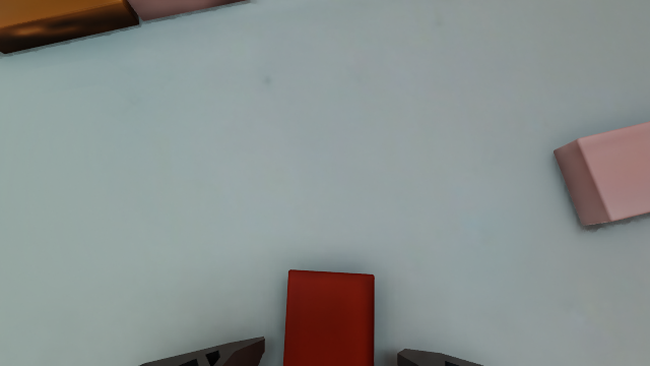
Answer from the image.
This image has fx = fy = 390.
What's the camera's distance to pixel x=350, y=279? I'd say 121 millimeters.
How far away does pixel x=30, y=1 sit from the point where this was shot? Approximately 146 millimeters.
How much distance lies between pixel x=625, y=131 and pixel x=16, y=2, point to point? Estimated: 223 millimeters.
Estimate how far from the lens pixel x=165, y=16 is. About 159 millimeters from the camera.
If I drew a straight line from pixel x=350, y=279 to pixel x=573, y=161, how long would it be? That's roughly 87 millimeters.
